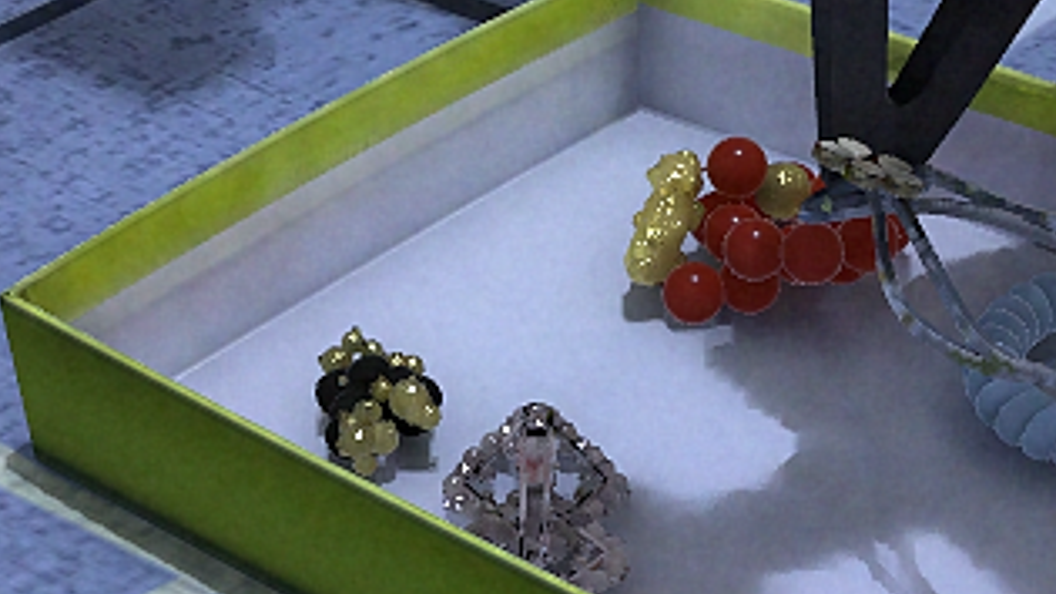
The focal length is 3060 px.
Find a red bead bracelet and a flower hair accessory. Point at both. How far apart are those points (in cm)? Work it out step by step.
Red bead bracelet: pixel (722, 229), depth ≈ 50.7 cm
Flower hair accessory: pixel (903, 189), depth ≈ 43.5 cm
Difference across the image ≈ 1.9 cm
Depth difference = 50.7 − 43.5 = 7.2 cm
Distance = √(difference across the image² + depth difference²) = √(1.9² + 7.2²) = 7.4 cm
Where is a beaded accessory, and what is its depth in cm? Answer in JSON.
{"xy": [393, 394], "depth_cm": 47.1}
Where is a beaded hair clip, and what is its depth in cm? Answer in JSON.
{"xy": [541, 525], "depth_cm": 44.0}
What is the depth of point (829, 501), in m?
0.463
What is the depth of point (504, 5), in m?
0.616
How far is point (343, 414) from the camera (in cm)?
47.2
